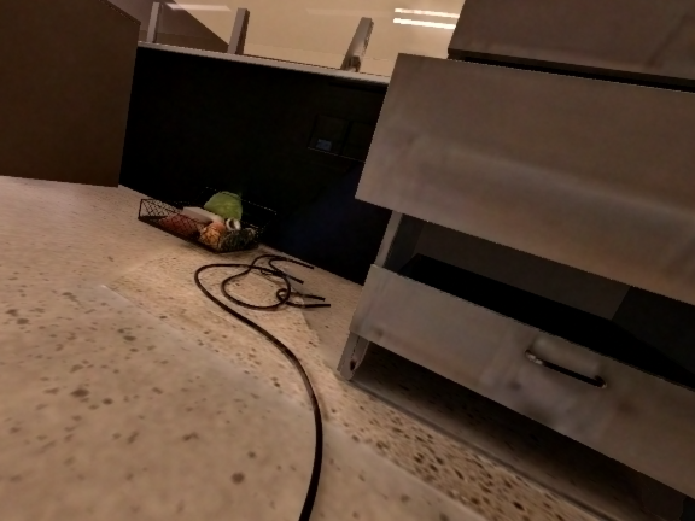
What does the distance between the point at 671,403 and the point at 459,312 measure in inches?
11.10

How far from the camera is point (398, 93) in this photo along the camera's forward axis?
30.2cm

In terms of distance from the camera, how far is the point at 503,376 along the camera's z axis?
1.736 ft

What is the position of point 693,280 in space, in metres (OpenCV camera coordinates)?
(0.258, 0.014, 0.254)

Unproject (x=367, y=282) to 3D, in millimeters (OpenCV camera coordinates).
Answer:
(49, 40, 583)

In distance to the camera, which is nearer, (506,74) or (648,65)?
(506,74)

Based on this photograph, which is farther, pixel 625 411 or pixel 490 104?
pixel 625 411

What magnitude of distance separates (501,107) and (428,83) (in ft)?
0.215

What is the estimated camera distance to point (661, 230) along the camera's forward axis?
256 mm

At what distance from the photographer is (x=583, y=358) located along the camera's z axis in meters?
0.493

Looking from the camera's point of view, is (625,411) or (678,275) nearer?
(678,275)

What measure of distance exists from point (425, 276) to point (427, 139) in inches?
32.10

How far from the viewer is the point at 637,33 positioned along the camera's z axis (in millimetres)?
434

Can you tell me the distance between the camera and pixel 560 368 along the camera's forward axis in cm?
47.5

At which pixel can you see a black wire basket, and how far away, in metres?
(210,247), 1.146 metres

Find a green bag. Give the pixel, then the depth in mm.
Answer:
[216, 203], 1469 mm

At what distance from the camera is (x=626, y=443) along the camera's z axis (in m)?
0.488

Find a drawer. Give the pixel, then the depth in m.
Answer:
(612, 367), 0.483 m

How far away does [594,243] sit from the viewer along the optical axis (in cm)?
27.0

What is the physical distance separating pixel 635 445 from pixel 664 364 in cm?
29.8
